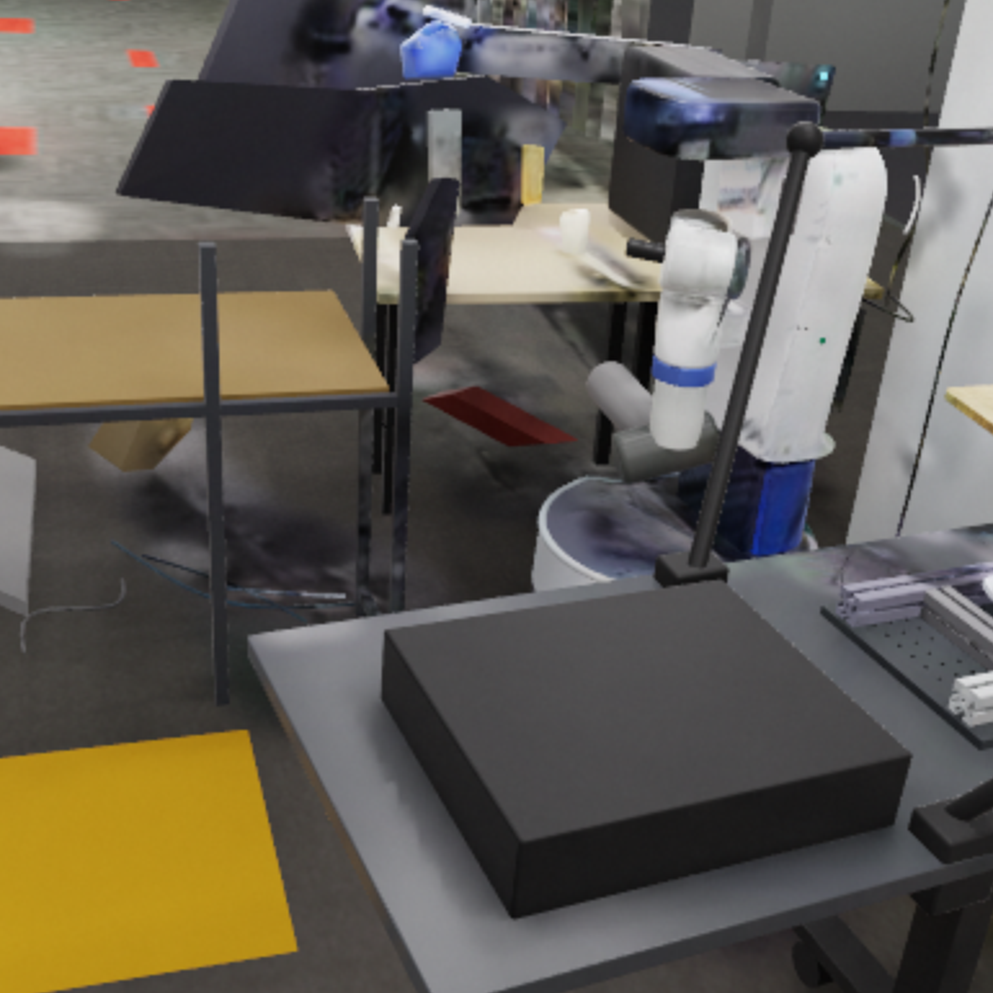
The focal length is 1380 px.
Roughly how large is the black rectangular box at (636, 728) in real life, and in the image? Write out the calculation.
Real size ≈ 43.1 cm
Edge pixels: (428, 780), (831, 680)
Size in pixels = √((831 - 428)² + (780 - 680)²) = 415 px
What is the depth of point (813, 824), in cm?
132.3
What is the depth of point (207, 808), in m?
2.54
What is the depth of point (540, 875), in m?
1.20
